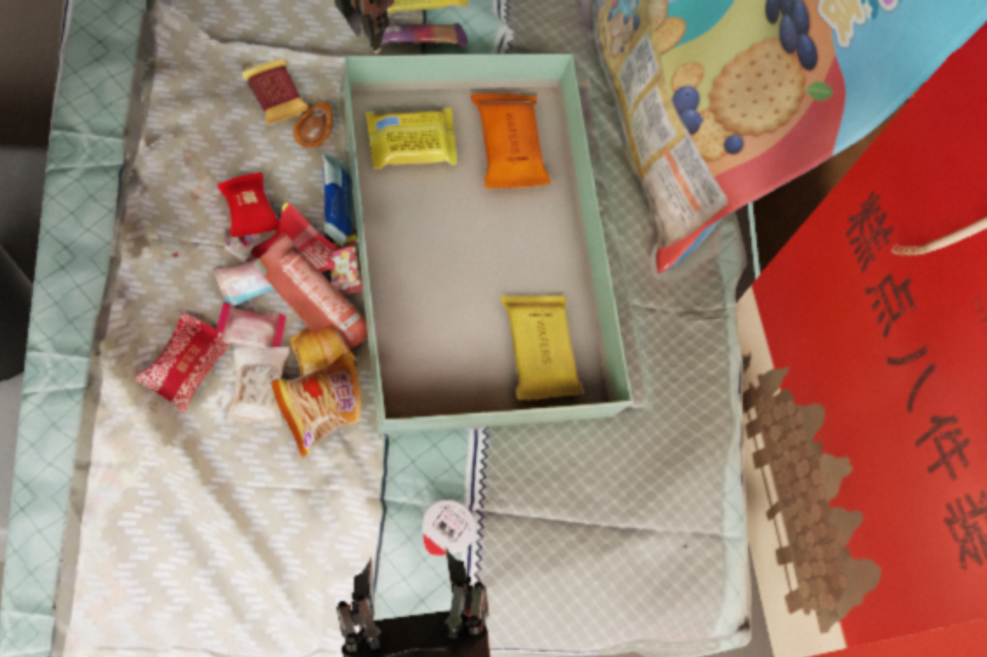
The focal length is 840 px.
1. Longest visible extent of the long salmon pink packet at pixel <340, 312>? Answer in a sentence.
The longest side of the long salmon pink packet at pixel <340, 312> is approximately 115 mm.
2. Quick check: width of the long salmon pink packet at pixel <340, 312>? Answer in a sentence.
Measured across, the long salmon pink packet at pixel <340, 312> comes to 42 mm.
